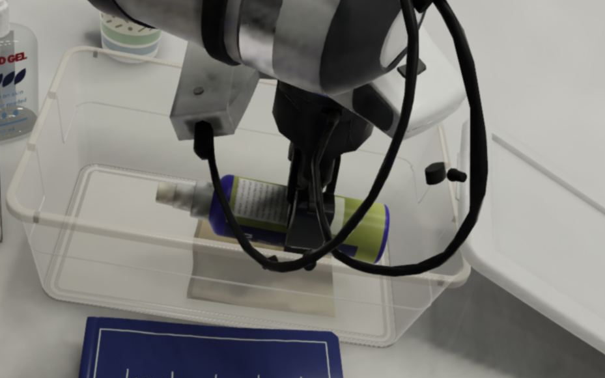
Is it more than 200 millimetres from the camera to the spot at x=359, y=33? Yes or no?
Yes.
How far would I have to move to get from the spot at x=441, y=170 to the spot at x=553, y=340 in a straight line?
I get 427 millimetres.
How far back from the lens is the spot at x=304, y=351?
That's 575 millimetres.
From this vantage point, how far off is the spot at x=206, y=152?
Around 462 millimetres.
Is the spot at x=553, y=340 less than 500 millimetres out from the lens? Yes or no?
No.
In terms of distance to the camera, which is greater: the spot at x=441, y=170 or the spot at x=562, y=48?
The spot at x=562, y=48 is farther.
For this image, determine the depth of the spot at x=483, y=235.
Maybe 588 millimetres.
